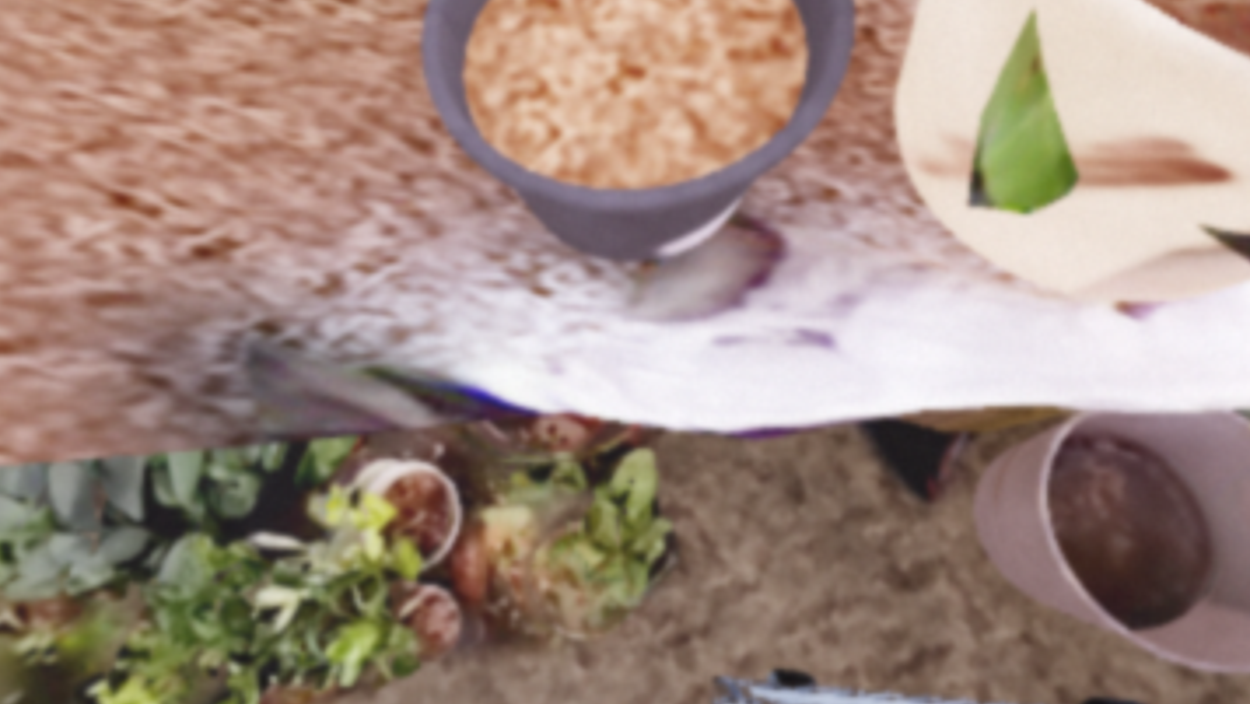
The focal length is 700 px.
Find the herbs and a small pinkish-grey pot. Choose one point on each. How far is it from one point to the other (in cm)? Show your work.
Herbs: pixel (344, 614), depth ≈ 87.2 cm
Small pinkish-grey pot: pixel (1206, 551), depth ≈ 81.9 cm
Difference in the image plane ≈ 102.7 cm
Depth difference = 87.2 - 81.9 = 5.3 cm
Distance = √(difference in the image plane² + depth difference²) = √(102.7² + 5.3²) = 102.8 cm
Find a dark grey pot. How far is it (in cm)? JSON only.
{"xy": [575, 33], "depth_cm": 23.6}
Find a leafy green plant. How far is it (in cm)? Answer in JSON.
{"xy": [572, 600], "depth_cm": 94.8}
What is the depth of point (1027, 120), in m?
0.17
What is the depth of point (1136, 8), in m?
0.13
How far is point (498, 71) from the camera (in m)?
0.23
